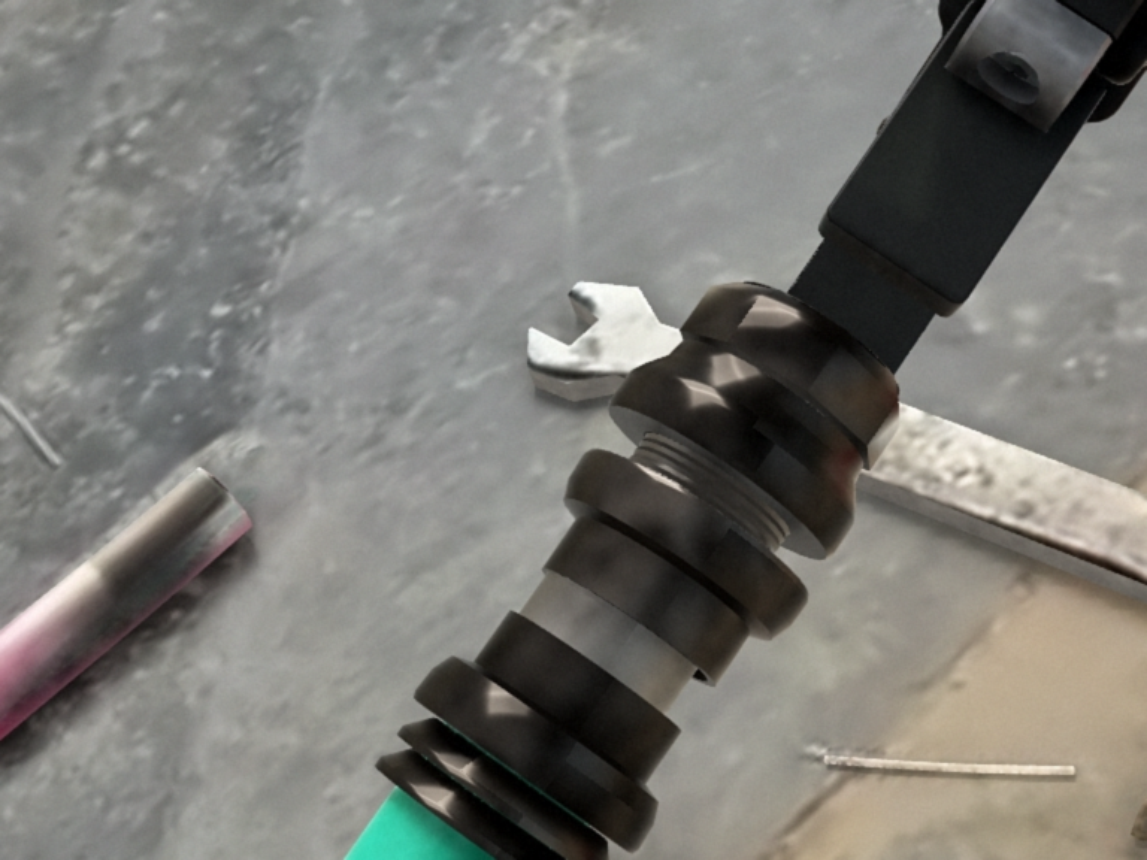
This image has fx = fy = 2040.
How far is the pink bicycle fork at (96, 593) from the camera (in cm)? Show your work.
Real span: about 2.3 cm
Edges: (76, 569), (129, 632)
Span in pixels = sqrt((129 - 76)^2 + (632 - 569)^2) = 82 px
Depth = focal length * real span / span in pixels = 2040 * 2.3 / 82 = 57.2 cm
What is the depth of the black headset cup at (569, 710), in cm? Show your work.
Real span: about 1.9 cm
Edges: (521, 777), (600, 667)
Span in pixels = sqrt((600 - 521)^2 + (777 - 667)^2) = 135 px
Depth = focal length * real span / span in pixels = 2040 * 1.9 / 135 = 28.7 cm
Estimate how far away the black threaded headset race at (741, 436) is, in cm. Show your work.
Real span: about 3.7 cm
Edges: (639, 365), (854, 515)
Span in pixels = sqrt((854 - 639)^2 + (515 - 365)^2) = 262 px
Depth = focal length * real span / span in pixels = 2040 * 3.7 / 262 = 28.8 cm
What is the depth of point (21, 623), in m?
0.568
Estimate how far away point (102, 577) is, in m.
0.573
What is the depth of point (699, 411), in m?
0.277
